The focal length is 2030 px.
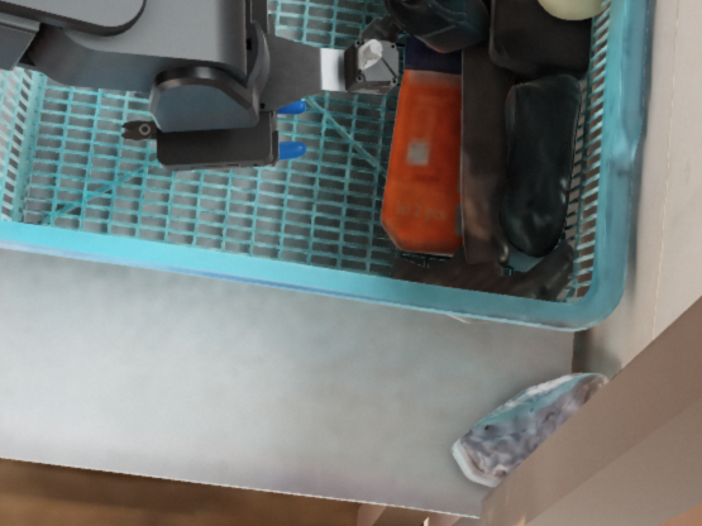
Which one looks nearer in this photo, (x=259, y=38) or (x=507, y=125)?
(x=259, y=38)

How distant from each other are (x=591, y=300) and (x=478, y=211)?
11.3cm

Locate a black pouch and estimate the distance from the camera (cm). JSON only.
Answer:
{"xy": [539, 218], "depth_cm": 124.8}

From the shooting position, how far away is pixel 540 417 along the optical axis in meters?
1.231

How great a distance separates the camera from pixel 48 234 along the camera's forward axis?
1178 millimetres

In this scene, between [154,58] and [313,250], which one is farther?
[313,250]

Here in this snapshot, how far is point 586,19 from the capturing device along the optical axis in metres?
1.285

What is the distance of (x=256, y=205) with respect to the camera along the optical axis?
130.3 centimetres

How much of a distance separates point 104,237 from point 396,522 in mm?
809

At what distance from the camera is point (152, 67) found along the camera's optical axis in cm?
105.5

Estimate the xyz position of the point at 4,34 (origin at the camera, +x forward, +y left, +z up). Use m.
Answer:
(1.020, 0.175, 0.115)

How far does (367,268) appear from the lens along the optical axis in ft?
4.261

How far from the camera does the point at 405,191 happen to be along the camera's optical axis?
129.7 cm

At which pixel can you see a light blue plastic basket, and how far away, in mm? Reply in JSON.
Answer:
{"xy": [53, 240], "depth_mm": 1177}

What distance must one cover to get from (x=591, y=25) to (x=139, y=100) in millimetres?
293

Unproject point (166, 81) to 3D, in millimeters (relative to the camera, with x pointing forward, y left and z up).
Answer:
(1057, 96, 95)

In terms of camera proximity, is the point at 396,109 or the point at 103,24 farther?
the point at 396,109

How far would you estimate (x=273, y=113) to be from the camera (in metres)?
1.158

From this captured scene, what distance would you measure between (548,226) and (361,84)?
0.573 ft
